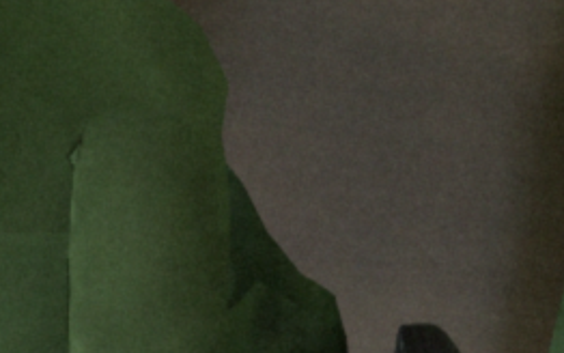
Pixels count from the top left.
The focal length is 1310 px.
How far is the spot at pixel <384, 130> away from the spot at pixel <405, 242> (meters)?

0.025 meters

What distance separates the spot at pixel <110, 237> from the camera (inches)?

3.2 inches

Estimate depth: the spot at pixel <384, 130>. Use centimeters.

17.2 centimeters

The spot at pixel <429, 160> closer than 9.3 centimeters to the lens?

no

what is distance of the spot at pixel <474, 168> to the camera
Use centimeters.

17.5 centimeters

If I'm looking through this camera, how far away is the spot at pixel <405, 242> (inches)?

7.5 inches

